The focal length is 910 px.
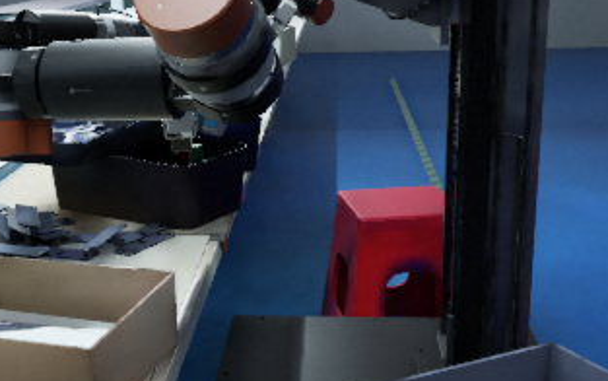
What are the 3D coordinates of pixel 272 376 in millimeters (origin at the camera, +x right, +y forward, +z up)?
(-53, 1543, -315)

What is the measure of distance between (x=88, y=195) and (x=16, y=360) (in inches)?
21.36

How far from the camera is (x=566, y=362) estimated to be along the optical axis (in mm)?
1117

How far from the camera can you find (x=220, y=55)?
719 millimetres

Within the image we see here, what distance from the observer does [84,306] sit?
32.31 inches

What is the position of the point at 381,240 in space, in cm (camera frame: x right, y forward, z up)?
(18.2, 218.6, -11.8)

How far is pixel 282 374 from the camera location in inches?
61.02

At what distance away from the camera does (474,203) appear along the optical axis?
138.4 centimetres

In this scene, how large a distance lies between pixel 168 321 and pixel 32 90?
0.255 meters

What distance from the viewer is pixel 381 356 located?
1.618 meters

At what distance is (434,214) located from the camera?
2.198 meters

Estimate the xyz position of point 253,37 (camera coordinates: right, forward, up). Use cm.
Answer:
(-4.1, 74.0, 12.4)

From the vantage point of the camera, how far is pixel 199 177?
110.8 cm

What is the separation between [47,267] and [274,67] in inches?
10.87

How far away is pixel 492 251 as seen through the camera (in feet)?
4.748

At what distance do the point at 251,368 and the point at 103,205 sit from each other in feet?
1.718
